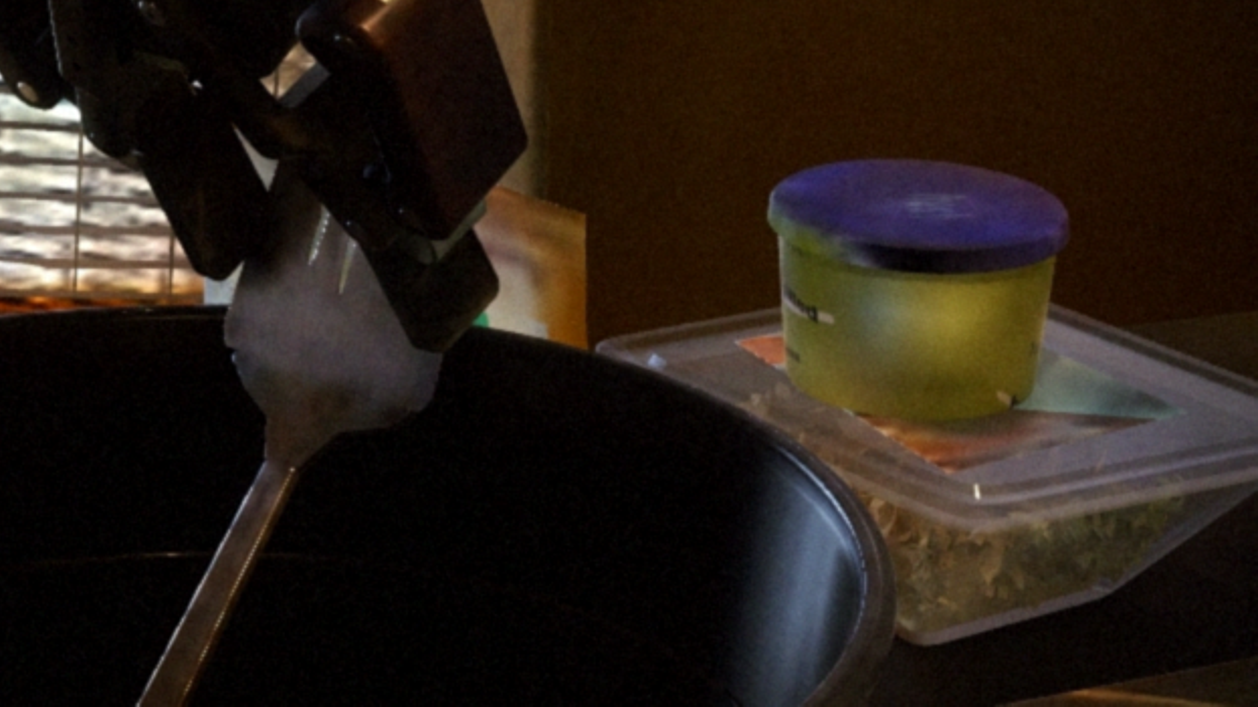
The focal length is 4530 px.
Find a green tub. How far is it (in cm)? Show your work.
Location: (857, 364)
Edge pixels: (783, 324), (1041, 341)
Apparent span = √((1041 - 783)² + (341 - 324)²) = 259 px
True span ≈ 8.5 cm
Depth = focal length · true span / apparent span = 4530 · 8.5 / 259 = 148.7 cm
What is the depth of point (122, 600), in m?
0.994
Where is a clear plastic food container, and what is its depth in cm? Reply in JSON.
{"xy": [984, 576], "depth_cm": 144.9}
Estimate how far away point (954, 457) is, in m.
1.449
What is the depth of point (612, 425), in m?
0.957
